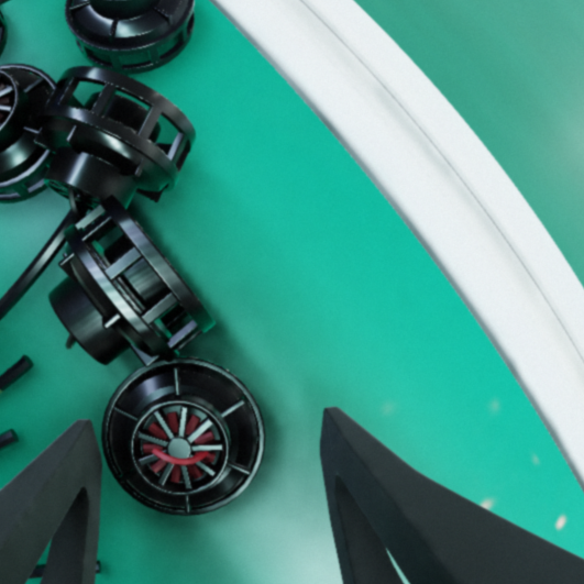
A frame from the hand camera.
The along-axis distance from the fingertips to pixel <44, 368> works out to 2.7 centimetres.
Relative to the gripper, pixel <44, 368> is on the left.
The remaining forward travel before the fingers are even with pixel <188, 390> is 1.0 centimetres.
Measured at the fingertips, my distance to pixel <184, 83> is 10.0 centimetres.
